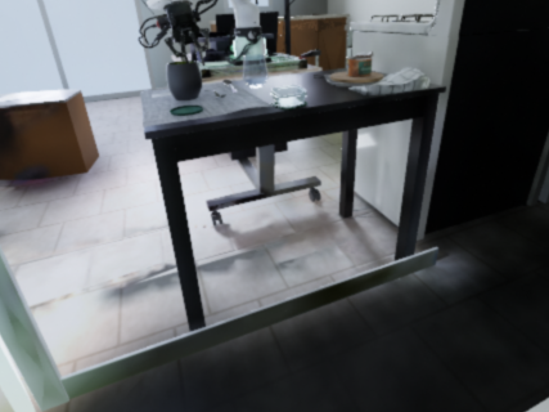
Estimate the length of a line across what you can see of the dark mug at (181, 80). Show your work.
Real span ≈ 9.9 cm
Edges: (167, 80), (201, 80)
Span in pixels = 201 - 167 = 34 px
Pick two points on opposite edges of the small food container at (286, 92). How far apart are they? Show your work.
Real span ≈ 9.2 cm
Edges: (272, 95), (306, 95)
Span in pixels = 306 - 272 = 34 px
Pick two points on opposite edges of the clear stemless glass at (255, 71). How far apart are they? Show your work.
Real span ≈ 10.7 cm
Edges: (255, 54), (255, 87)
Span in pixels = 87 - 54 = 33 px
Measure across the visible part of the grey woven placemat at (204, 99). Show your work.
Real span ≈ 33.2 cm
Edges: (142, 109), (250, 92)
Span in pixels = √((250 - 142)² + (109 - 92)²) = 109 px
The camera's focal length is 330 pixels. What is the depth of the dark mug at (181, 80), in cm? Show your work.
Depth = focal length · real span / span in pixels = 330 · 9.9 / 34 = 96.1 cm
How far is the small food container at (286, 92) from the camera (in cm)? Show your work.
Depth = focal length · real span / span in pixels = 330 · 9.2 / 34 = 89.3 cm
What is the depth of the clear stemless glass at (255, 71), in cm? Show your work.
Depth = focal length · real span / span in pixels = 330 · 10.7 / 33 = 107.0 cm
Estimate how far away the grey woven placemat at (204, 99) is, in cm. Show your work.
Depth = focal length · real span / span in pixels = 330 · 33.2 / 109 = 100.5 cm
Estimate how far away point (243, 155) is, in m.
2.167
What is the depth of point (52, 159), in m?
2.260
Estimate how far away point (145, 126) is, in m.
0.797
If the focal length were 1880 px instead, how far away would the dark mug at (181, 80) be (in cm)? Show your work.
Depth = focal length · real span / span in pixels = 1880 · 9.9 / 34 = 547.4 cm
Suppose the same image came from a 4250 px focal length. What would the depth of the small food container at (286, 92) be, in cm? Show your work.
Depth = focal length · real span / span in pixels = 4250 · 9.2 / 34 = 1150.0 cm
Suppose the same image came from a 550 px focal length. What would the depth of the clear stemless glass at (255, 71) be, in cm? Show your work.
Depth = focal length · real span / span in pixels = 550 · 10.7 / 33 = 178.3 cm
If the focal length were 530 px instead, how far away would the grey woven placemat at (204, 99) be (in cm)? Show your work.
Depth = focal length · real span / span in pixels = 530 · 33.2 / 109 = 161.4 cm
